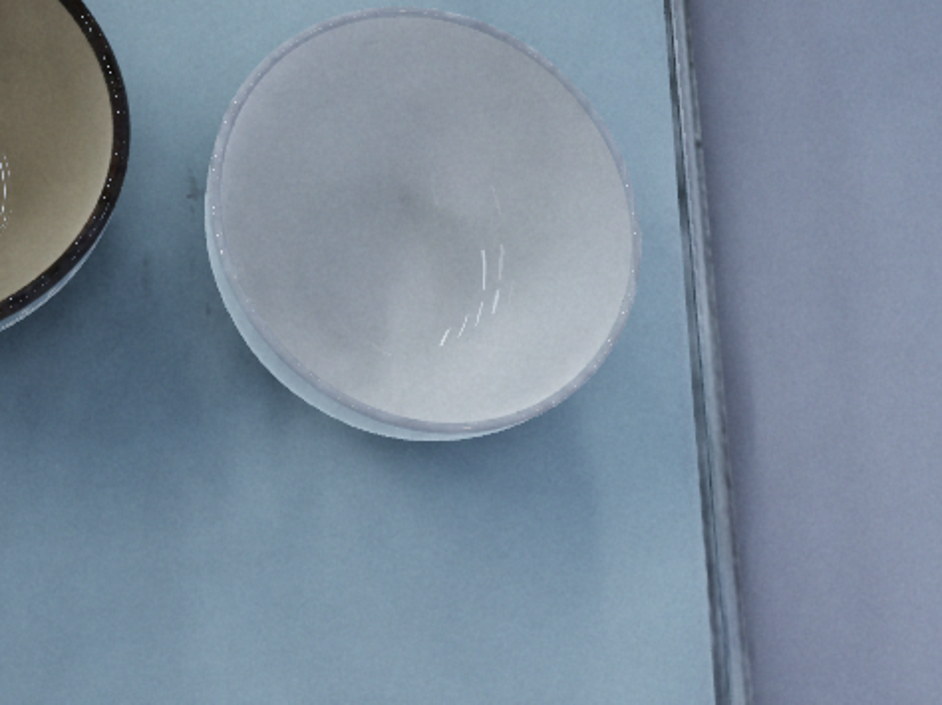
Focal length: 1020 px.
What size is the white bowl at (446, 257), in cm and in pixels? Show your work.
Real span ≈ 12.0 cm
Edge pixels: (204, 223), (639, 223)
Span in the image = 639 - 204 = 435 px
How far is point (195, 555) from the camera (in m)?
0.286
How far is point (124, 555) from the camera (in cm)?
27.9
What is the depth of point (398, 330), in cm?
31.5
